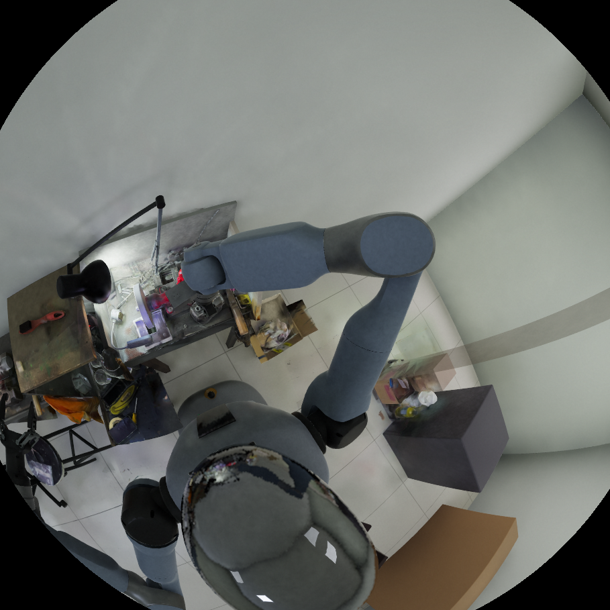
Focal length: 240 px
Which is further off, the black stool seen at (102, 449) or the black lamp shade seen at (96, 287)?
=> black stool
Depth of the tool rest plate seen at (164, 332) from the viewer? Use cm.
=> 67.2
What's the distance from my viewpoint to pixel (200, 266)? Use cm.
=> 40.3
What is the direct line distance between the black lamp shade seen at (96, 287) and the tool rest plate seen at (164, 332)? Use cm.
=> 25.7
